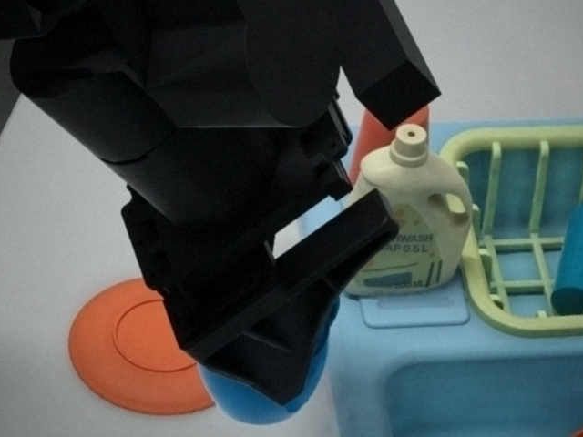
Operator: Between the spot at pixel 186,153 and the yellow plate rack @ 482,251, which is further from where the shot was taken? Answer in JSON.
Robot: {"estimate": "yellow plate rack @ 482,251"}
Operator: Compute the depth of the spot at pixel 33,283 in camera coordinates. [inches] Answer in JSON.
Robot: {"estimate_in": 52.9}
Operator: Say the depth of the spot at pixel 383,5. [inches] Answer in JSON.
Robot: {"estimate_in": 38.8}
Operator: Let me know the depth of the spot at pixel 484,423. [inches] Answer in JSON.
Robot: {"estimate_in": 48.3}
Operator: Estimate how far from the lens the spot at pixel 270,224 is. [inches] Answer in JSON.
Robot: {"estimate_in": 39.7}
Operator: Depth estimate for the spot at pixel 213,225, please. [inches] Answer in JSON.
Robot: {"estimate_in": 40.0}
